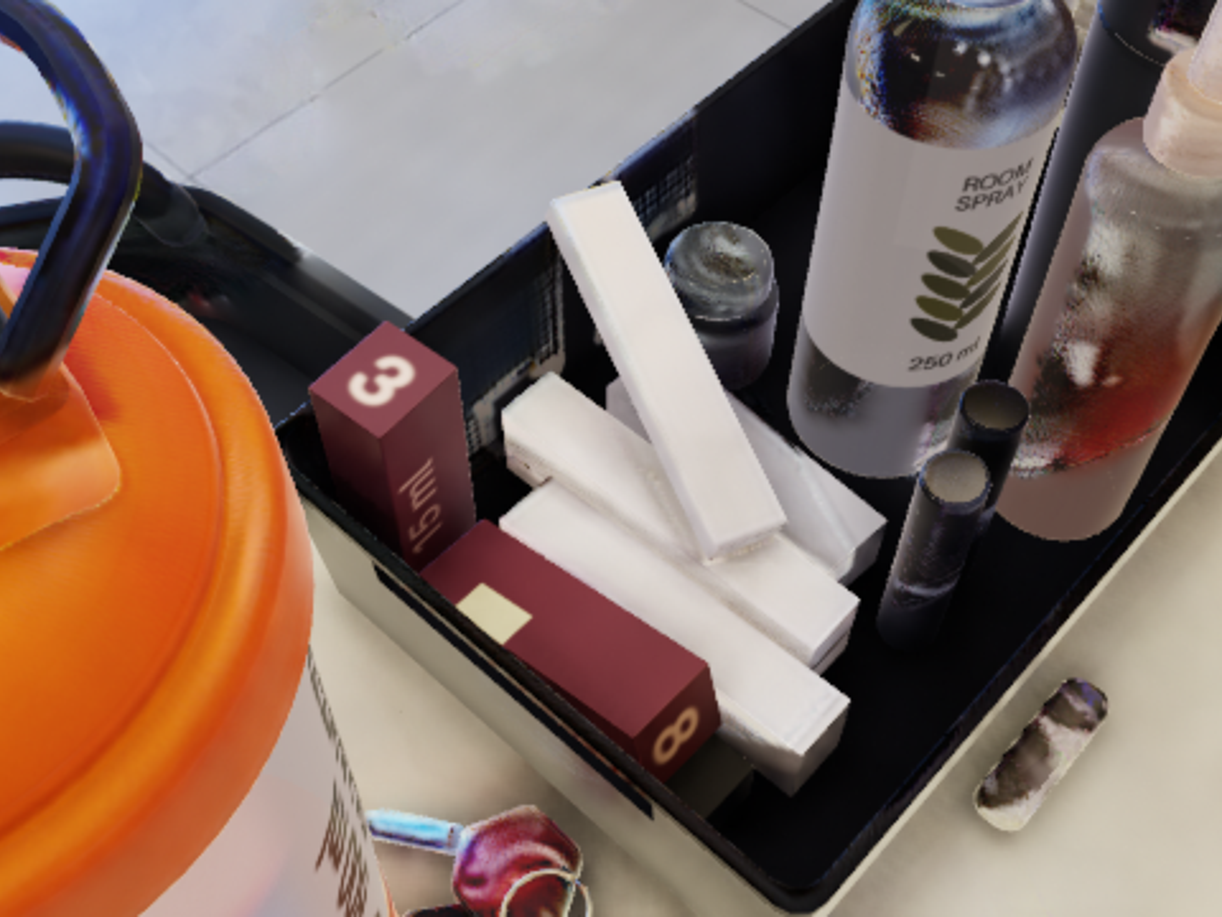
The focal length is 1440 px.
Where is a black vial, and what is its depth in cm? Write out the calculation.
Position in the image: (927, 592)
Opposite edges: (901, 540), (964, 561)
Span in the image = √((964 − 901)² + (561 − 540)²) = 66 px
Real span ≈ 1.5 cm
Distance = focal length × real span ÷ span in the image = 1440 × 1.5 ÷ 66 = 32.7 cm
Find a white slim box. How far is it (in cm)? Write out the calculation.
Position in the image: (617, 250)
Opposite edges: (580, 191), (749, 544)
Span in the image = √((749 − 580)² + (544 − 191)²) = 391 px
Real span ≈ 9.8 cm
Distance = focal length × real span ÷ span in the image = 1440 × 9.8 ÷ 391 = 36.1 cm
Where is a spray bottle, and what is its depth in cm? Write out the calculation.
Position in the image: (1169, 230)
Opposite edges: (1049, 266), (1218, 325)
Span in the image = √((1218 − 1049)² + (325 − 266)²) = 179 px
Real span ≈ 3.7 cm
Distance = focal length × real span ÷ span in the image = 1440 × 3.7 ÷ 179 = 29.8 cm
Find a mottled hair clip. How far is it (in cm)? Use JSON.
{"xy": [1042, 734], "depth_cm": 34.2}
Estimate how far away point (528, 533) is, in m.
0.353
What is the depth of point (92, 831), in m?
0.140
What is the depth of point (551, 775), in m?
0.336
